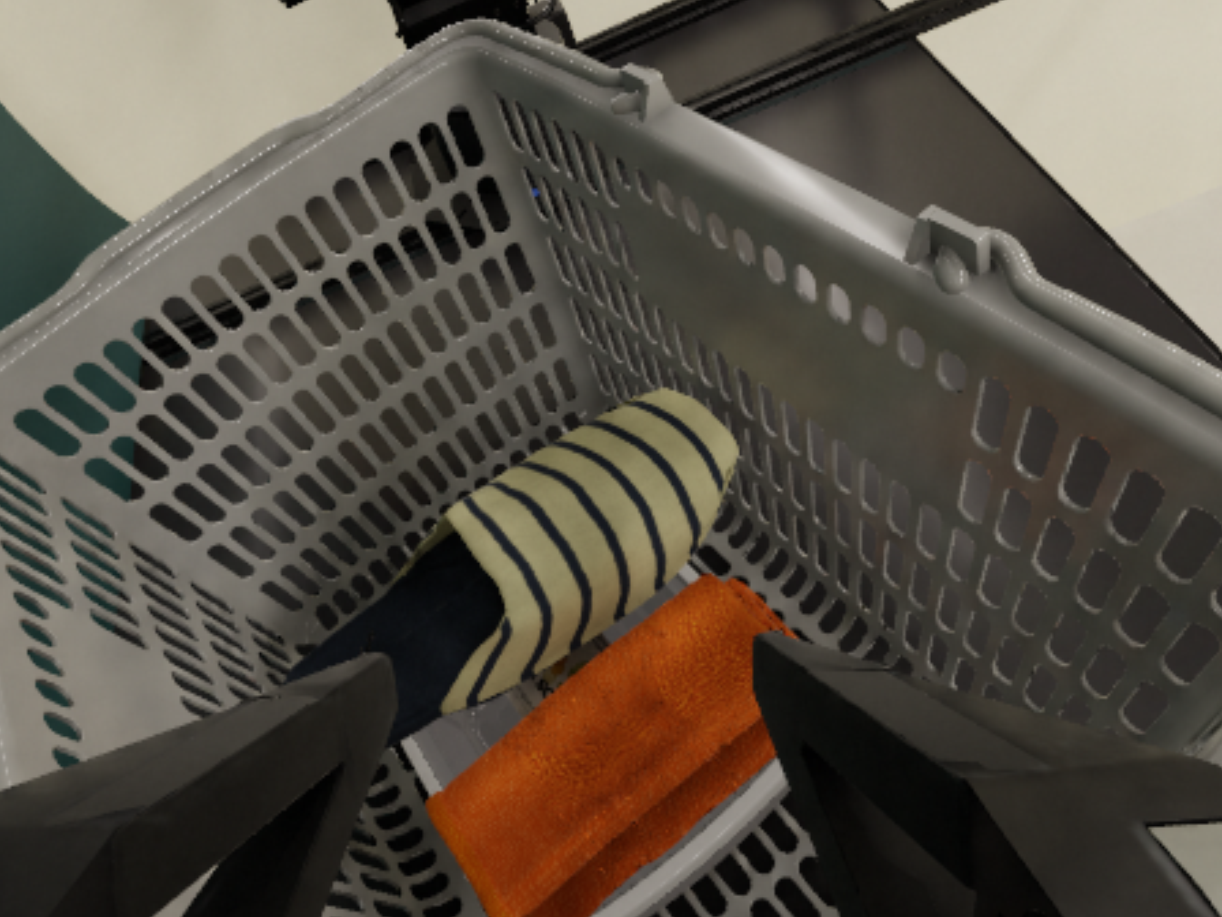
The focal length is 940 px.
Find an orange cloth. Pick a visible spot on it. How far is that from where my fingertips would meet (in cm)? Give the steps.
Where the fingertips would meet: at (571, 666), depth ≈ 15.7 cm
Orange cloth: at (576, 770), depth ≈ 36.9 cm
Forward = object depth - fingertip depth = 36.9 - 15.7 = 21.2 cm
Right of the fingertips ≈ -0.1 cm
Down from the fingertips ≈ 8.4 cm
Distance = sqrt(forward^2 + right^2 + down^2) = sqrt(21.2^2 + (-0.1)^2 + 8.4^2) = 22.8 cm
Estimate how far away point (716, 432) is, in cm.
43.0
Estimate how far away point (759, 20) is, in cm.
84.4
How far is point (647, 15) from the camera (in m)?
0.875
